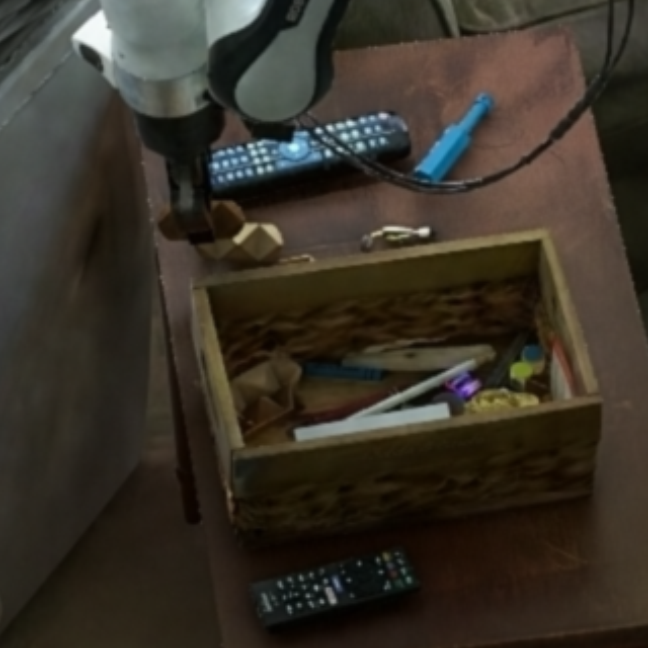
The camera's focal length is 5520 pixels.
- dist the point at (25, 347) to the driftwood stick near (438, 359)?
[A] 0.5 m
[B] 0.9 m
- [A]
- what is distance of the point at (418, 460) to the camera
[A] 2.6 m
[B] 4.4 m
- [B]
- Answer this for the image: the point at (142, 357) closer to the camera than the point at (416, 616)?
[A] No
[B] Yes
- [A]
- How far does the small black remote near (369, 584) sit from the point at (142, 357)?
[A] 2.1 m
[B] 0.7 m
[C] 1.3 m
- [B]
